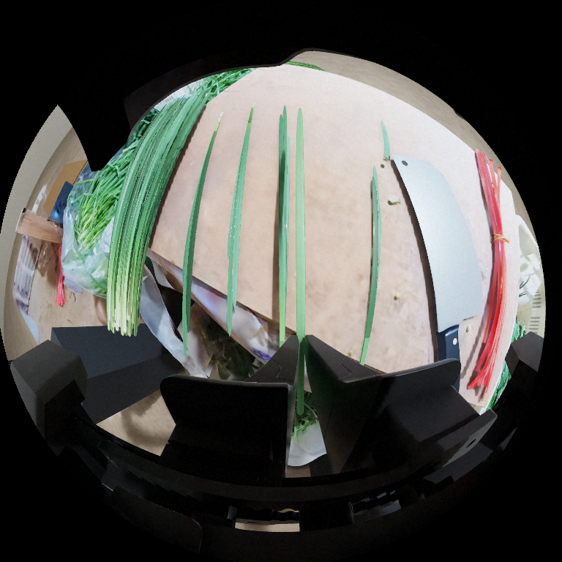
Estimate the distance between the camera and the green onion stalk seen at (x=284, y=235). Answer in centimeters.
Around 16.4 centimetres.
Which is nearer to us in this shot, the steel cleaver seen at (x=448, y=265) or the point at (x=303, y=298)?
The point at (x=303, y=298).
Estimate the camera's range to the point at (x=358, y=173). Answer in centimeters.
Around 17.5 centimetres.
